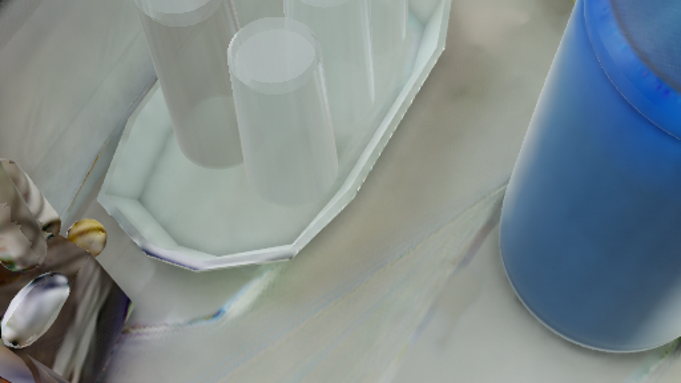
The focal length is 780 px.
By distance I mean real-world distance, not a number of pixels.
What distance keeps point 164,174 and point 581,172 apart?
0.985 ft

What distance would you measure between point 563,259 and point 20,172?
0.933 feet

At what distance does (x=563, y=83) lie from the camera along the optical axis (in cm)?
34.7

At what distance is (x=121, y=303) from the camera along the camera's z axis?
0.484 meters

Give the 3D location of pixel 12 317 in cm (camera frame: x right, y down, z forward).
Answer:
(-15.1, 5.8, 35.9)

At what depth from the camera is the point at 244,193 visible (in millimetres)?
533

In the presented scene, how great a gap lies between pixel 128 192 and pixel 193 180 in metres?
0.044

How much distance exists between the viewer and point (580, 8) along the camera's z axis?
324 millimetres

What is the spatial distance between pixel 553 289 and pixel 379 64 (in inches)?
8.93

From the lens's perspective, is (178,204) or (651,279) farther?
(178,204)

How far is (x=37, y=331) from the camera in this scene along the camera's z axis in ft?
1.191

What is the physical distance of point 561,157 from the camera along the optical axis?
363mm

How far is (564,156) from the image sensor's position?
0.360 meters

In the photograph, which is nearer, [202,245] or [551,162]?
[551,162]

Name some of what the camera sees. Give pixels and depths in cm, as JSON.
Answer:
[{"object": "pale tray", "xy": [173, 226], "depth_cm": 52.3}, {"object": "clear glass", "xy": [272, 113], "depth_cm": 43.8}]

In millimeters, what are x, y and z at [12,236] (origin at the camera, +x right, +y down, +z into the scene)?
(-162, 22, 384)

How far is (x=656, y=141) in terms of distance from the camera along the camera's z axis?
0.298m

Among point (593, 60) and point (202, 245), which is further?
point (202, 245)
